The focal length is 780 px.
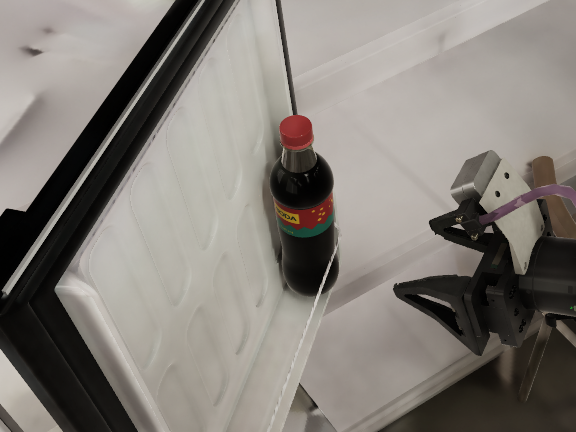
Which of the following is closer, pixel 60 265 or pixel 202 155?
pixel 60 265

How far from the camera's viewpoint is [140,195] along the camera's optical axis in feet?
1.820

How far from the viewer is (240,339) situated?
810mm

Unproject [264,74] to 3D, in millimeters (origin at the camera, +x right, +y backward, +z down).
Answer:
(-22, -728, -132)

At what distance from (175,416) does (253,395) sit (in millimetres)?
151

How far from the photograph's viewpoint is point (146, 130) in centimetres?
53.0

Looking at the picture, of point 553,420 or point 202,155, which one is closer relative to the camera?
point 202,155

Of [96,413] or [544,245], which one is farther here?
[544,245]

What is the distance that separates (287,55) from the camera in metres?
0.769

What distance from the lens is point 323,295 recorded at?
2.922 ft

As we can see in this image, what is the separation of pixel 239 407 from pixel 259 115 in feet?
0.997

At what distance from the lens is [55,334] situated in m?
0.466

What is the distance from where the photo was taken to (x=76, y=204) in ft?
1.517

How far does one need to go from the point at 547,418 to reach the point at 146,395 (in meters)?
1.301

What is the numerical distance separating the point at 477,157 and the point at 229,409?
39.3cm

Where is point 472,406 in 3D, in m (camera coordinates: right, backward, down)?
(0.402, -1.684, 0.415)

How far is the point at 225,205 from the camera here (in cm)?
69.9
